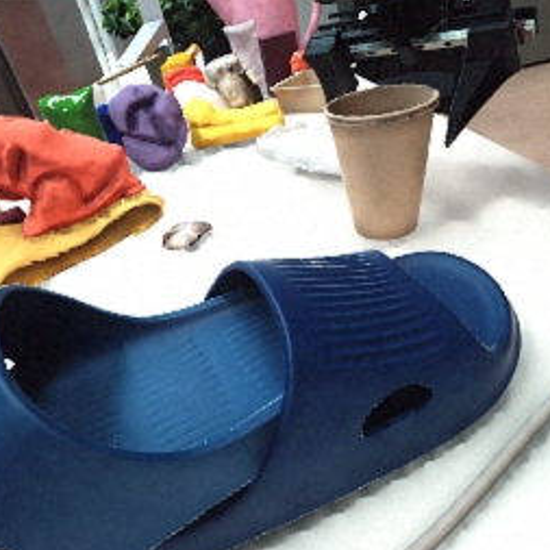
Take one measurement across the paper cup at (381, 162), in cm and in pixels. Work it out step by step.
Real span ~ 12.3 cm
Endpoints: (381, 87), (381, 240)
Span in the image = 240 - 87 = 153 px
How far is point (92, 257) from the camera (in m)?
0.43
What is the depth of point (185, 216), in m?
0.47
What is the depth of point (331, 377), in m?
0.17
